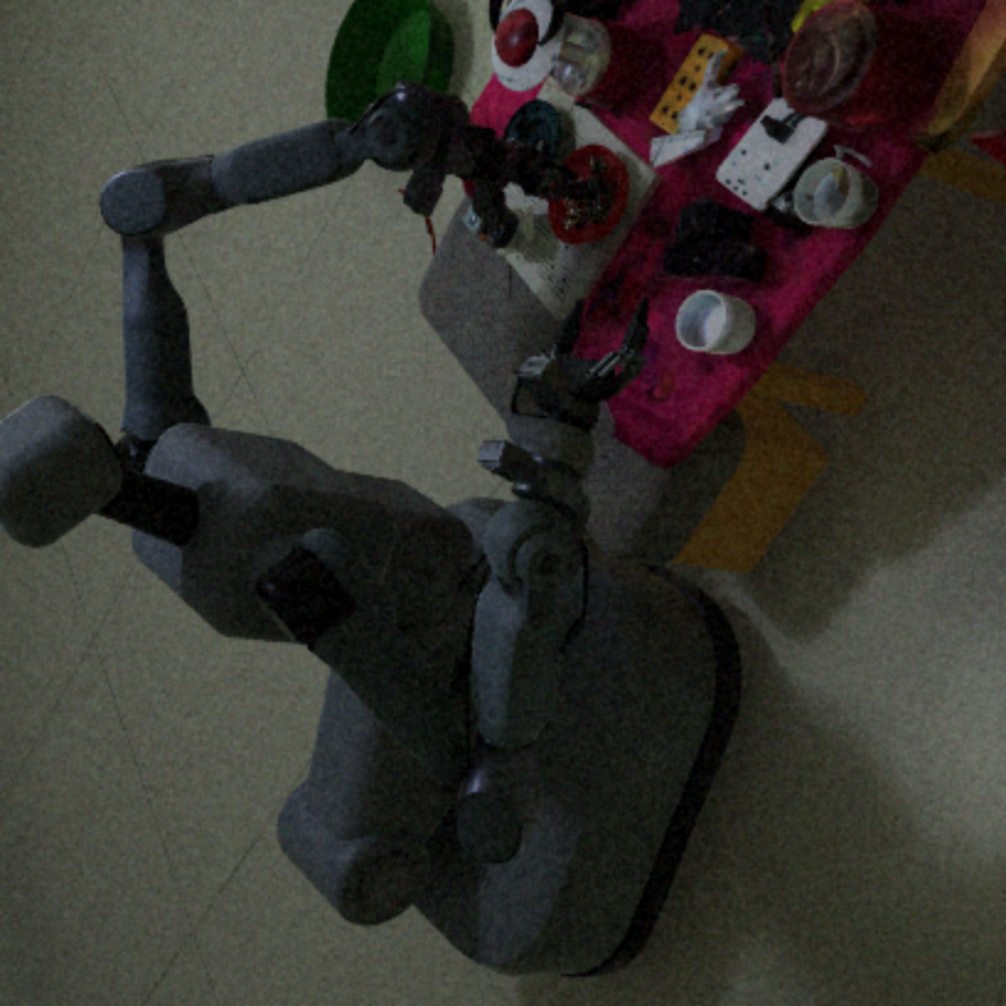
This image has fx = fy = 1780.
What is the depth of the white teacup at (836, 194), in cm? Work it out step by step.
True size: about 9.3 cm
Edges: (836, 145), (836, 228)
Size in pixels = 228 - 145 = 83 px
Depth = focal length * true size / size in pixels = 1780 * 9.3 / 83 = 199.4 cm
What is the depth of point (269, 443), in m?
2.30
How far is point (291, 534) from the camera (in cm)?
207.7
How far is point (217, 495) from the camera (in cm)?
212.7
